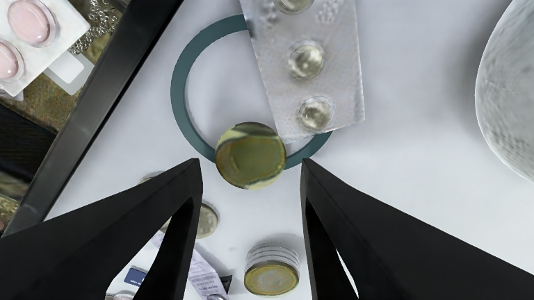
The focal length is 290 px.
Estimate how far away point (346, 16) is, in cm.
8.4
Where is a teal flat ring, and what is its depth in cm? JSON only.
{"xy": [187, 55], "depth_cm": 9.1}
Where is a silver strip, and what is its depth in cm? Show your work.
Position in the image: (327, 63)
Opposite edges: (260, 72), (358, 44)
Apparent size = √((358 - 260)² + (72 - 44)²) = 102 px
True size ≈ 3.1 cm
Distance from the camera = focal length · true size / apparent size = 290 · 3.1 / 102 = 8.8 cm
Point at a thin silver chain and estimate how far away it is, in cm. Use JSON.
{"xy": [81, 43], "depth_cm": 8.4}
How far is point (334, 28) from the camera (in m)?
0.086
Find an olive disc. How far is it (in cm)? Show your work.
Position in the image: (247, 144)
Opposite edges: (214, 155), (286, 155)
Apparent size = 286 - 214 = 72 px
True size ≈ 2.7 cm
Distance from the camera = focal length · true size / apparent size = 290 · 2.7 / 72 = 10.9 cm
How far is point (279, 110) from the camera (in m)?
0.101
